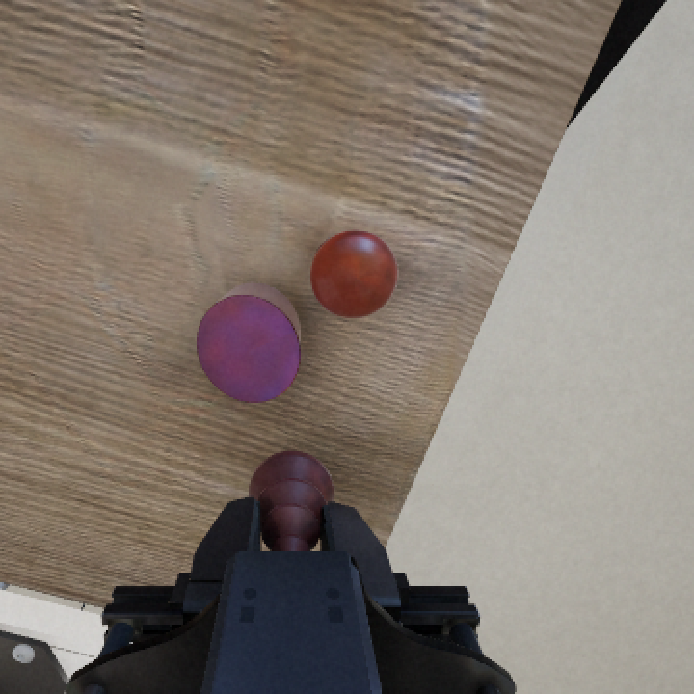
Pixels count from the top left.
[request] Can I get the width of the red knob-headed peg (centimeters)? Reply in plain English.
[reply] The red knob-headed peg measures 2.8 cm across.
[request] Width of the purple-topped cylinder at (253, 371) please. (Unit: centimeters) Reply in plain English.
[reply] Width-wise, the purple-topped cylinder at (253, 371) comes in at 3.8 cm.
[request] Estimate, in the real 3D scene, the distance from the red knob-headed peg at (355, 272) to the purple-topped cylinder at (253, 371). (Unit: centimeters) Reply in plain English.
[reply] The 3D distance between the red knob-headed peg at (355, 272) and the purple-topped cylinder at (253, 371) comes to 5.4 cm.
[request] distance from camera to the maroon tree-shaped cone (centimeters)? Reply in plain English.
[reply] Measured from the camera, the maroon tree-shaped cone is 15.4 cm away.
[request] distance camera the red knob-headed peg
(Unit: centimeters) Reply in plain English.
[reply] The camera sees the red knob-headed peg at a depth of 13.9 cm.
